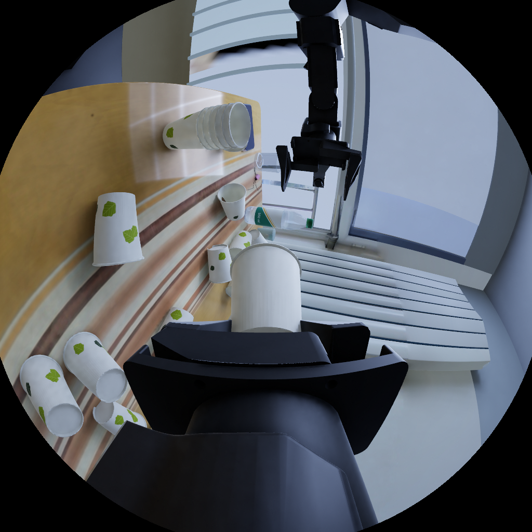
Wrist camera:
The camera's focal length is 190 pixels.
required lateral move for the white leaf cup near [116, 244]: Left
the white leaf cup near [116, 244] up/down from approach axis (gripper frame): Up: 7.2 centimetres
